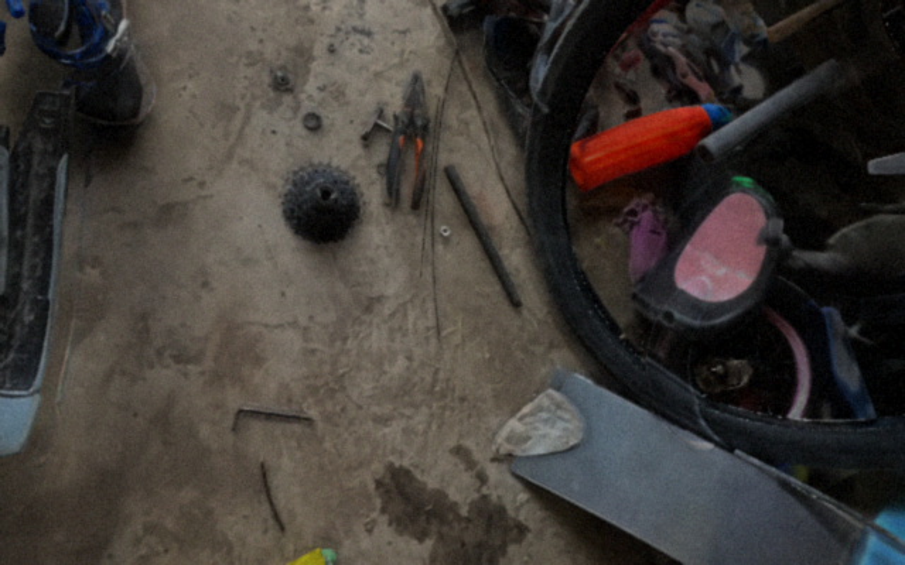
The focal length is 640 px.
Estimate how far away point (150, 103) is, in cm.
79.3
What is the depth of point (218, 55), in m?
0.85
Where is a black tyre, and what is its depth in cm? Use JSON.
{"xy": [581, 31], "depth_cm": 73.1}
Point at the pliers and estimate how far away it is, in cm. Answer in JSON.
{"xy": [407, 119], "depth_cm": 89.7}
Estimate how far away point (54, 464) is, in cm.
74.0
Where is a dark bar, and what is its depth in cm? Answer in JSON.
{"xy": [480, 232], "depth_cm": 90.3}
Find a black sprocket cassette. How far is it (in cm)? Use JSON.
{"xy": [324, 195], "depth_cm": 82.3}
